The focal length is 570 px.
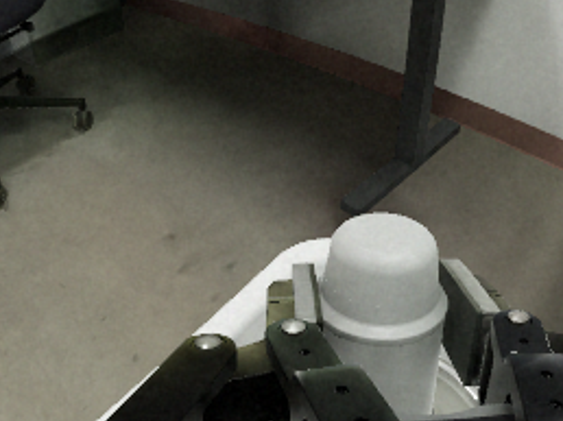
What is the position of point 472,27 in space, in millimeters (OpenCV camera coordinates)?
(545, -517, 1510)

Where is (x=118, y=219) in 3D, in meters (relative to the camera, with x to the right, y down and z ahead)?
(-0.407, 0.022, 1.398)

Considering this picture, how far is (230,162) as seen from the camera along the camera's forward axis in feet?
5.150

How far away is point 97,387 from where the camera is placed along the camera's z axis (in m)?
1.032

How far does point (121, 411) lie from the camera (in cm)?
9.4

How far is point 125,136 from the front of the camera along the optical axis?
1.680 metres

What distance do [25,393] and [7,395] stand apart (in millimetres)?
38

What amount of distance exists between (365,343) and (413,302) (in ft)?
0.052

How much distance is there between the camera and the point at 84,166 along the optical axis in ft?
5.143

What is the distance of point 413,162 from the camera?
1.496 m

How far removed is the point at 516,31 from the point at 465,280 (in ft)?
4.908

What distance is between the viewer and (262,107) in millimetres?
1786

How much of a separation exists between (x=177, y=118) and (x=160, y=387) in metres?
1.702

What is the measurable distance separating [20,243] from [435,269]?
1.377 meters

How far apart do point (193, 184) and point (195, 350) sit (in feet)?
4.608

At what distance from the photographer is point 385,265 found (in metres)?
0.137

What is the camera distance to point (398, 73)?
1.773 metres

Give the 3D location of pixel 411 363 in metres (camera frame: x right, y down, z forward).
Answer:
(0.034, 0.040, 0.145)
